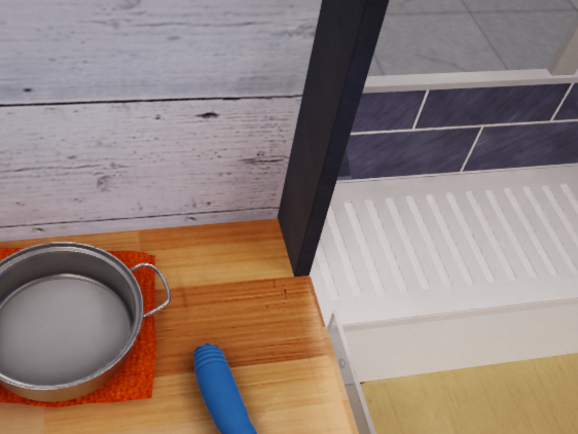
Please tell me whether the fork at (230,410) or the spot at pixel (522,418) is farther from the camera.
1: the fork at (230,410) 2: the spot at pixel (522,418)
Answer: 2
How far back is the spot at pixel (558,8) relative to the spot at pixel (384,425), as seen by the camera?
1: 2.77m 2: 5.80m 3: 1.33m
Answer: 3
Range to the silver metal pot at (49,319)?
1: 0.44m 2: 0.16m 3: 0.31m 4: 0.22m
Answer: 1
Which is closer to the camera if you compare the spot at pixel (475,91) and the spot at pixel (2,262)?
1: the spot at pixel (475,91) 2: the spot at pixel (2,262)
Answer: 2
Could you estimate how far the spot at pixel (317,160) is from the camera?
1: 0.42m 2: 0.86m
Answer: 1
